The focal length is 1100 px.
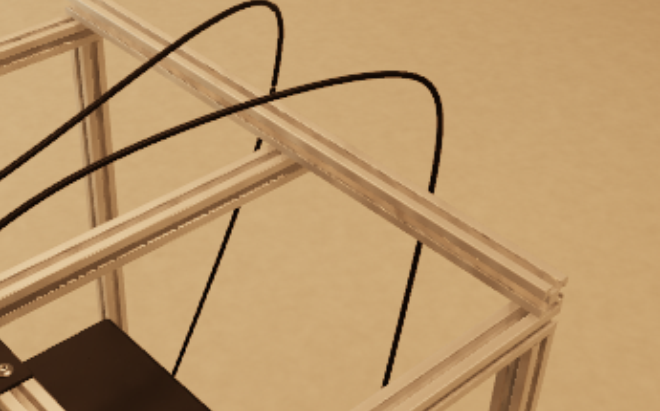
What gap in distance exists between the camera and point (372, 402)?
1.768 ft

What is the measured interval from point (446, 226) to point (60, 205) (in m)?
1.181

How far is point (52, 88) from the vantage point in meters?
1.976

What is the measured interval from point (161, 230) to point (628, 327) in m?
1.030

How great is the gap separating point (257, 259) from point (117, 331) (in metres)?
0.646

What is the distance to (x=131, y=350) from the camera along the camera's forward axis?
96.0 centimetres

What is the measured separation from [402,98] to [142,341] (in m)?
0.760

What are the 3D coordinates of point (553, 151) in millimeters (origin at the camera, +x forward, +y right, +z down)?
(1885, 377, -90)

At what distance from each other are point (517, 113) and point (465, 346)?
144.2cm

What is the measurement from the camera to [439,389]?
549 mm

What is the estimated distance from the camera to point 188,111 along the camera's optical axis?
6.347ft

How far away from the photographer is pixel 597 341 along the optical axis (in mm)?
1515

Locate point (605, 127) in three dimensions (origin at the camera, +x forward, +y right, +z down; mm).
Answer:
(1956, 481, -137)

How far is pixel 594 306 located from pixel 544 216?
21.0 centimetres

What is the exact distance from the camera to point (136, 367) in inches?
37.15

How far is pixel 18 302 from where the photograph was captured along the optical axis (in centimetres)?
60.2

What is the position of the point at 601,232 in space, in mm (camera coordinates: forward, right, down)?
(1711, 415, 41)

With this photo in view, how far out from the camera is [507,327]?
1.957 feet
